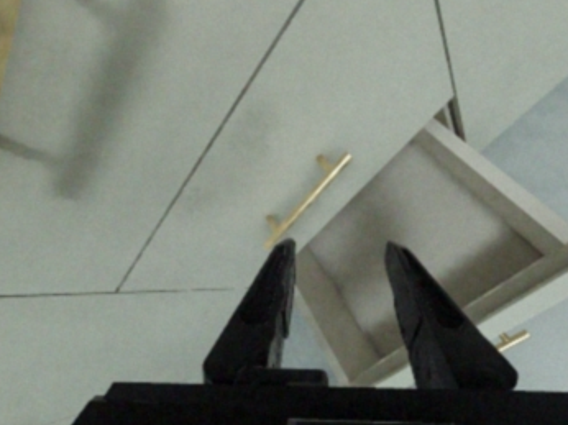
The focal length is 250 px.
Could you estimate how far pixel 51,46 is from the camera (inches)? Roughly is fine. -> 6 inches
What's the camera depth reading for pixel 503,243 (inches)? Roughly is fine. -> 14 inches
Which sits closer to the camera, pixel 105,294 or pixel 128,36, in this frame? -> pixel 128,36
